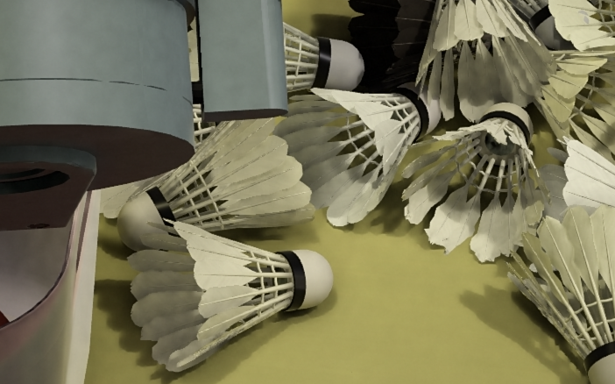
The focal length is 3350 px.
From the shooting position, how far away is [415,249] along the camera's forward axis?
153.7 cm

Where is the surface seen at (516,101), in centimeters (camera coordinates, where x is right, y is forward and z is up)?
(9.9, 158.5, 4.3)

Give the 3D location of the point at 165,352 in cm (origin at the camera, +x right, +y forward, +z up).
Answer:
(-6.3, 148.5, -7.1)

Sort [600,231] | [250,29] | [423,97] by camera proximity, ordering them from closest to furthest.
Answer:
1. [250,29]
2. [600,231]
3. [423,97]

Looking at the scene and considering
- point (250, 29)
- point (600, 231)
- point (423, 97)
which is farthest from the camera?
point (423, 97)

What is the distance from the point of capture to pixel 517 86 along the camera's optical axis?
5.203ft

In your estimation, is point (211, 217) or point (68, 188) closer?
point (68, 188)

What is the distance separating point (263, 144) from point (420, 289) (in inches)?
3.83

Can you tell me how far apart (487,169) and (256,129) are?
0.399 ft

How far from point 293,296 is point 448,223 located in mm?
95

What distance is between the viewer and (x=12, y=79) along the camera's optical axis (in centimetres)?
67.2

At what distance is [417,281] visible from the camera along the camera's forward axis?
152.2 cm

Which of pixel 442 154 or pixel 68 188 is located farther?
pixel 442 154

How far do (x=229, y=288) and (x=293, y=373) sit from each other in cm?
5.3

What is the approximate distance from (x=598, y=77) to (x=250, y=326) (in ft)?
0.810

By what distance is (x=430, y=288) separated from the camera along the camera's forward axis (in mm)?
1519

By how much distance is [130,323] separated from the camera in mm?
1499

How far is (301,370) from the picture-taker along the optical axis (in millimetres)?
1480

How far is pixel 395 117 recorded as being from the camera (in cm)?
157.8

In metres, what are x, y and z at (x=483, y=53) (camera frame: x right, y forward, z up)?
(0.084, 1.595, 0.066)

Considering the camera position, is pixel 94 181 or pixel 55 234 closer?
pixel 94 181

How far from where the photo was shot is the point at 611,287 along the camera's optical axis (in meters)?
1.464

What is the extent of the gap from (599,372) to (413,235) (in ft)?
0.432
